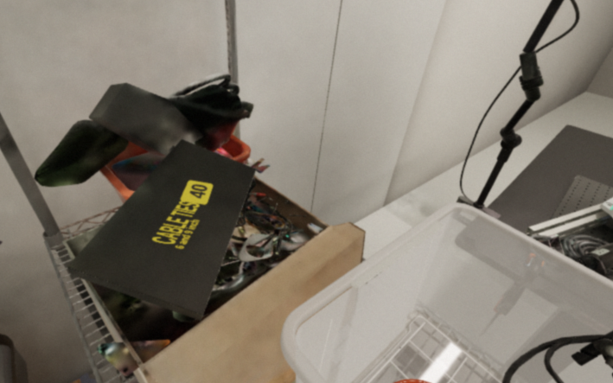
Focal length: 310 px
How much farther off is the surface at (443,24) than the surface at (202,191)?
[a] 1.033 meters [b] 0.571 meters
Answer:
a
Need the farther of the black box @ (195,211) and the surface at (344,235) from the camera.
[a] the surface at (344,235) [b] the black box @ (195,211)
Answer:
a
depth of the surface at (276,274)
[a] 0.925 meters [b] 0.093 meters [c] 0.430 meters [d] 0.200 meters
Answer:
c
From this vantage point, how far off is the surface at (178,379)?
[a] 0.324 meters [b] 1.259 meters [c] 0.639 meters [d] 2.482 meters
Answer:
a
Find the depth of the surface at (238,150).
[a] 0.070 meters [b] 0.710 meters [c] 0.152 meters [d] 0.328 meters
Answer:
b
